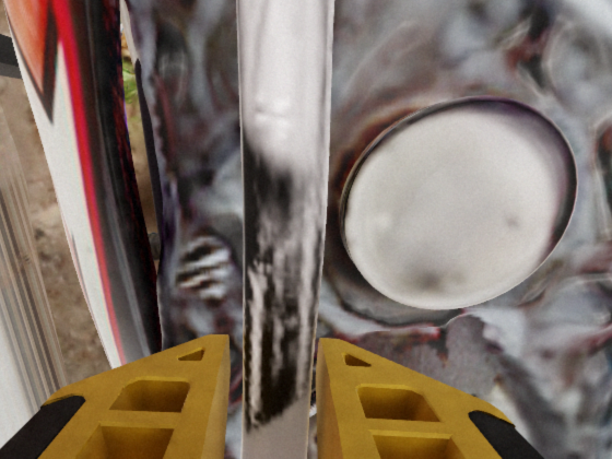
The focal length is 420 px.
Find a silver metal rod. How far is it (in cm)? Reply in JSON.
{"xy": [287, 97], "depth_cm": 6.7}
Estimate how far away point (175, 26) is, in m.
0.119
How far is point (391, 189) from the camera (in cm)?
10.8
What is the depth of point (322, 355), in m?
0.083
